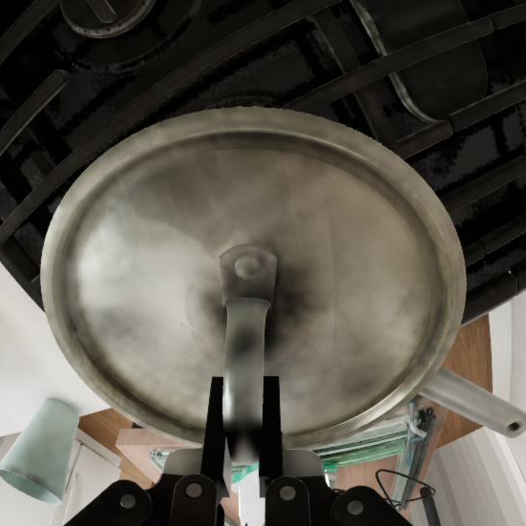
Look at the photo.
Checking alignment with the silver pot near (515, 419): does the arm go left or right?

right

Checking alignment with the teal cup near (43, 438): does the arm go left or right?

left

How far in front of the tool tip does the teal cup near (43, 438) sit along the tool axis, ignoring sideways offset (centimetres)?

approx. 7.5 centimetres

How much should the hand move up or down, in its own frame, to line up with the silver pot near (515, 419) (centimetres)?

down 8.0 centimetres

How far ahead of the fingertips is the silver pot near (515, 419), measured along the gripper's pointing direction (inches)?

approx. 0.5 inches

